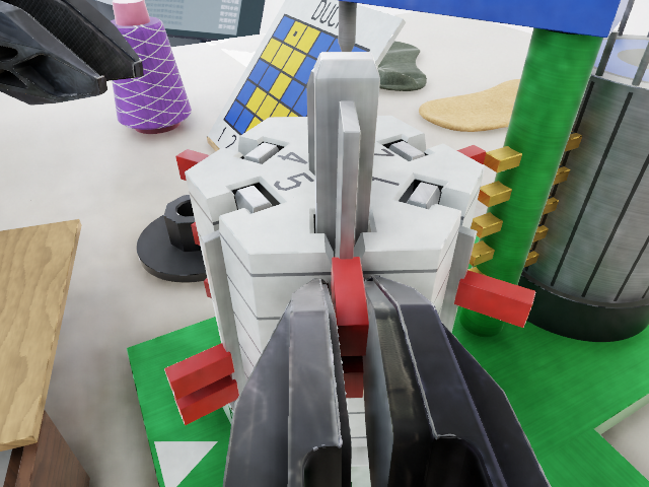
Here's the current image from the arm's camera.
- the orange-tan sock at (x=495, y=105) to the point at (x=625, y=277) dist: 30.8 centimeters
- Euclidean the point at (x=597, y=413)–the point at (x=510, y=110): 33.4 centimeters
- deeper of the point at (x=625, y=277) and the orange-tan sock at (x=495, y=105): The orange-tan sock at (x=495, y=105)
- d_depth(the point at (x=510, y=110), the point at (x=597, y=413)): 26.2 centimeters
